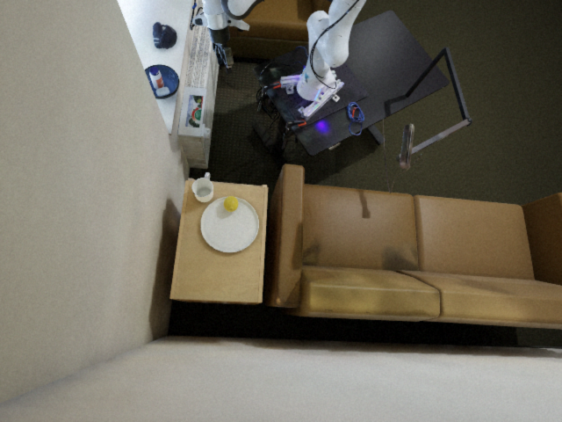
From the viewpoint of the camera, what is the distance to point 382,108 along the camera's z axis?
1808 millimetres

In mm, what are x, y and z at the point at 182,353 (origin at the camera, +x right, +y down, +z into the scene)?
(-366, 529, 1204)

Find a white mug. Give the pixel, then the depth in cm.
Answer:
[204, 192], 153.1 cm

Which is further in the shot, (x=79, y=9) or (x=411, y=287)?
(x=411, y=287)

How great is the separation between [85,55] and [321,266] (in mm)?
1383

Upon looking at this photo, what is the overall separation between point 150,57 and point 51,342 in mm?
1447

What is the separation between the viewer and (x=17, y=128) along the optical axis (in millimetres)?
544

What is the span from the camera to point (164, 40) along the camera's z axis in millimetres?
1654

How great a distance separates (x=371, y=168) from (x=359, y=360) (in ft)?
5.46

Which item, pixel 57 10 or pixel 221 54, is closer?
pixel 57 10

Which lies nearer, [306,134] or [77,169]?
[77,169]

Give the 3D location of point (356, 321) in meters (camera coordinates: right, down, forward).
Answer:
(0.517, 0.751, 2.214)

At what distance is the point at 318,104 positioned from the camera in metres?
1.70

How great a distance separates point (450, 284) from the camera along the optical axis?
1533mm

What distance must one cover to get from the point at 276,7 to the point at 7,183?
229.4 centimetres

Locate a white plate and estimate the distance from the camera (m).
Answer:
(239, 235), 1.495 m

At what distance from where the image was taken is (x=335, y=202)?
6.239 ft

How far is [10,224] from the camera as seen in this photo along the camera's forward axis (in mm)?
545

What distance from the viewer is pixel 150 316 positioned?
4.877ft
